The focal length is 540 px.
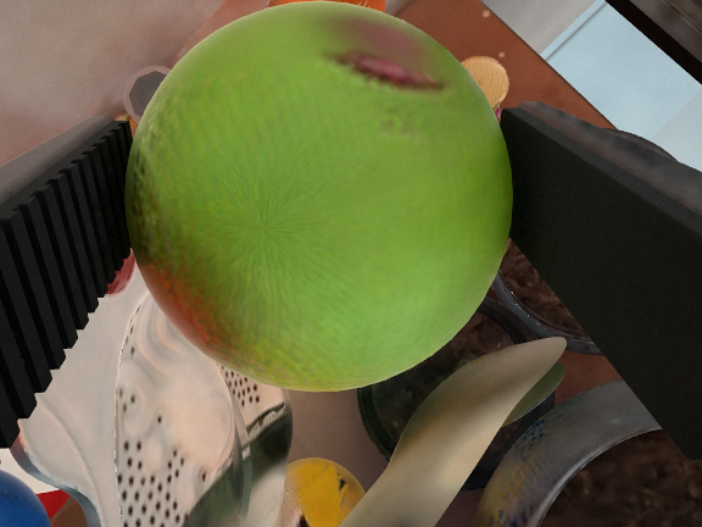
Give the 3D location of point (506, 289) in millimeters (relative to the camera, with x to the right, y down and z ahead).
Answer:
(91, 15, 321)

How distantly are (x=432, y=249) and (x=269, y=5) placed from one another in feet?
0.576

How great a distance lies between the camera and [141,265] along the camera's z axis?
0.084 meters

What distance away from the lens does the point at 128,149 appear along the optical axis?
93 mm

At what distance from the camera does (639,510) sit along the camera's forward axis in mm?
242

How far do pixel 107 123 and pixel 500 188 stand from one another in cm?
6.7

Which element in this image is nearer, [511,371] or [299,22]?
[299,22]

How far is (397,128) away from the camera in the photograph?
0.070 metres

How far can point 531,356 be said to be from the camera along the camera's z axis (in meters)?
0.227

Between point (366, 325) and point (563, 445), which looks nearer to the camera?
point (366, 325)

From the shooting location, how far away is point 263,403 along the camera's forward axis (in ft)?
1.080

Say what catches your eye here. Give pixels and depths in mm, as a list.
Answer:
- green sphere [350, 154]: 68 mm

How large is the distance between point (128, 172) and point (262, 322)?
0.034m

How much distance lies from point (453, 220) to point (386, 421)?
259 mm

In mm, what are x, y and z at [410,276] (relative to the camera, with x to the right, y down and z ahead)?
(8, 2, 73)

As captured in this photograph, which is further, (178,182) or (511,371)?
(511,371)

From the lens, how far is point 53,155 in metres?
0.072

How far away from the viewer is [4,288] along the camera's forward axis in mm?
53
